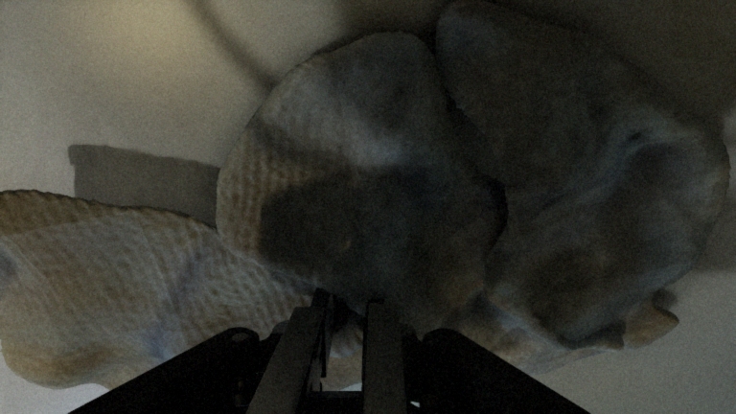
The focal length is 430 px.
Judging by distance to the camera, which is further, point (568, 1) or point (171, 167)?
point (171, 167)

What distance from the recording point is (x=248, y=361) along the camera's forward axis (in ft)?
0.434

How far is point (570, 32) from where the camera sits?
0.142 meters

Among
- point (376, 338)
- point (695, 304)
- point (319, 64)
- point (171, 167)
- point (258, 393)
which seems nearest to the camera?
point (258, 393)

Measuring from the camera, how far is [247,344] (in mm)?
132

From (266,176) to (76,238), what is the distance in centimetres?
7.5

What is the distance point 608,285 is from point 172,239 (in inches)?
7.03

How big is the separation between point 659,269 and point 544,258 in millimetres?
55

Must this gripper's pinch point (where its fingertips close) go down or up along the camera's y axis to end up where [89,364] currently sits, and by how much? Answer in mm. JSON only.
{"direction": "down", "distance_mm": 26}

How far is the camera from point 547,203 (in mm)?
137

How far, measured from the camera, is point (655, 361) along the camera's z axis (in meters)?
0.271

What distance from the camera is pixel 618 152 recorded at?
0.146 meters

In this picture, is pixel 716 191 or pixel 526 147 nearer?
pixel 526 147

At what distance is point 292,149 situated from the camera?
15.9 centimetres

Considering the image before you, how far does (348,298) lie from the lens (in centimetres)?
17.0

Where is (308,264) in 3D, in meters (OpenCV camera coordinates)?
(-0.023, 0.023, 0.165)

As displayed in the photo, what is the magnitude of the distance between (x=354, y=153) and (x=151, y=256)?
0.090m

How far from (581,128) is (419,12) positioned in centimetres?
6.9

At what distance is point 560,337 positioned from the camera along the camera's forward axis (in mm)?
179

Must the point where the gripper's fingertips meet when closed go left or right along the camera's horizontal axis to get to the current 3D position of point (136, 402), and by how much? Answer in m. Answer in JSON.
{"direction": "left", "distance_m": 0.049}

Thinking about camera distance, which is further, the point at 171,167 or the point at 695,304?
the point at 695,304

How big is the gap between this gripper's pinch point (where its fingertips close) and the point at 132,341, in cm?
9.8

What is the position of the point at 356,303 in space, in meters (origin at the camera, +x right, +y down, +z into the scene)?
(-0.005, 0.039, 0.172)

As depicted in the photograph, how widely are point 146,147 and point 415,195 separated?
115mm

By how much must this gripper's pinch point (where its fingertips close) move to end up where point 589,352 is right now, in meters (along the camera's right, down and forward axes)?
(0.121, 0.030, 0.028)

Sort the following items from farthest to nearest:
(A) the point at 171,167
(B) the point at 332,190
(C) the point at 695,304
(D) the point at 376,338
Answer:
(C) the point at 695,304
(A) the point at 171,167
(B) the point at 332,190
(D) the point at 376,338

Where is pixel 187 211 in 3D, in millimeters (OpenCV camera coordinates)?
(-84, 2, 198)
